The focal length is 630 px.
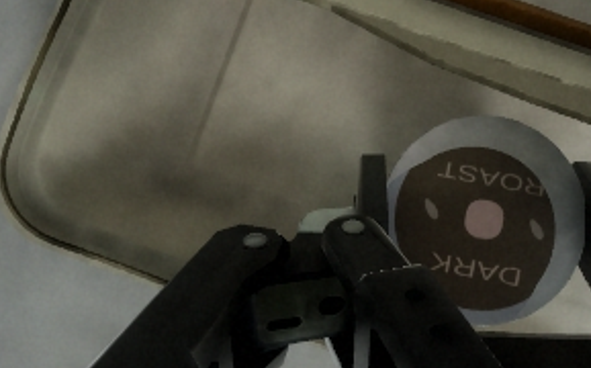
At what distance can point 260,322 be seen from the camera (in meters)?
0.119

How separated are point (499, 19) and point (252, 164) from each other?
0.159 m

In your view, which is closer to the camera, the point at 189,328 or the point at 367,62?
the point at 189,328

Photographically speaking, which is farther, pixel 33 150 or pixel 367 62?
pixel 367 62

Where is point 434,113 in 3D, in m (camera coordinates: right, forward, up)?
(0.048, 0.213, 0.024)

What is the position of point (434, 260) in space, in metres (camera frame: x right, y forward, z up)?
(0.033, 0.149, -0.018)

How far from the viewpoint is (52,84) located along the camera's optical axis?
0.603ft

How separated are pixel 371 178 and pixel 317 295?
39mm

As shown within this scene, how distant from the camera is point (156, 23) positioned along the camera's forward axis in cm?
20.3

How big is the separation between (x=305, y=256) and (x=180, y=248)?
0.070m

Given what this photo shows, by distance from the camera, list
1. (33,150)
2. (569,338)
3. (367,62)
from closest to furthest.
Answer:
(569,338) → (33,150) → (367,62)

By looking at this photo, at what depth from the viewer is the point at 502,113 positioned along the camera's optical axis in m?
0.211

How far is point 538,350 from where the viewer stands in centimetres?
9.2

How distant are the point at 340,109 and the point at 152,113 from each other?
6.2 centimetres

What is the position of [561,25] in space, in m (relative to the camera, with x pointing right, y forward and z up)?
(0.026, 0.059, 0.015)

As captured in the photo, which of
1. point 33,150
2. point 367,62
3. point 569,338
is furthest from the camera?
point 367,62

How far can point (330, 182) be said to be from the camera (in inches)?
8.42

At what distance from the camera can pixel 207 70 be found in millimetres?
222

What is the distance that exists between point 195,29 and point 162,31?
0.049ft

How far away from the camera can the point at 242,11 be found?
0.223 meters

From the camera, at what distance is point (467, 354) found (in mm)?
81
